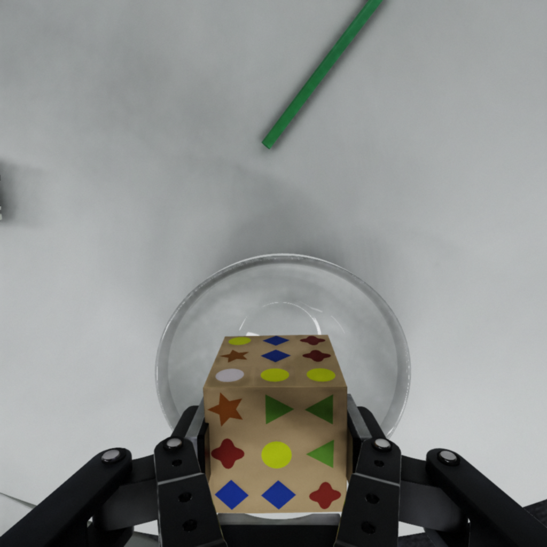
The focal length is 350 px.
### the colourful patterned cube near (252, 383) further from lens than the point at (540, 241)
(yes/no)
no

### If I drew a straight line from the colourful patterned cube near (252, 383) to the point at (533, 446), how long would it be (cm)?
32 centimetres

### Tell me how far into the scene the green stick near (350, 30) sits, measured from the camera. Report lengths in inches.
9 inches

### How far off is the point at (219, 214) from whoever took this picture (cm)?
27 centimetres

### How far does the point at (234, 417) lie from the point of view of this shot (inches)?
5 inches

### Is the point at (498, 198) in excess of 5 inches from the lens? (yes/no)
yes

